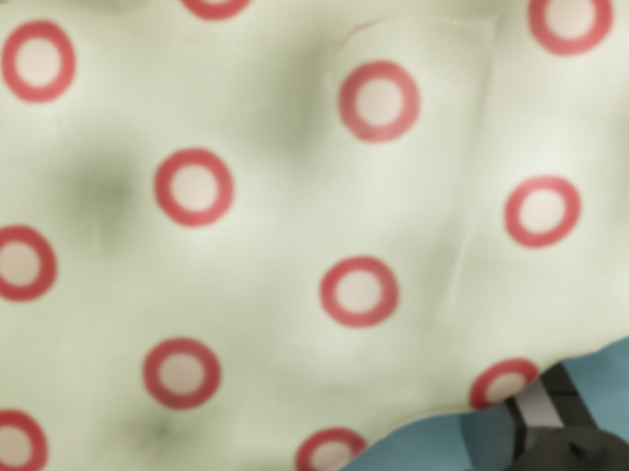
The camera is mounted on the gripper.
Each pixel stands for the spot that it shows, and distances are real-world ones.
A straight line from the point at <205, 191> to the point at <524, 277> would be 4.6 centimetres long.
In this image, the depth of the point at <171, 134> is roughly 14.7 centimetres.
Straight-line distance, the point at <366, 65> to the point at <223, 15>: 2.0 centimetres.
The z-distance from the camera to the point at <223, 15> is 14.8 centimetres.
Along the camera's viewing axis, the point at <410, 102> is 14.8 centimetres out.
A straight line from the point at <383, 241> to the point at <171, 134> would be 3.2 centimetres long.
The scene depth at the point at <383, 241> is 15.2 centimetres.
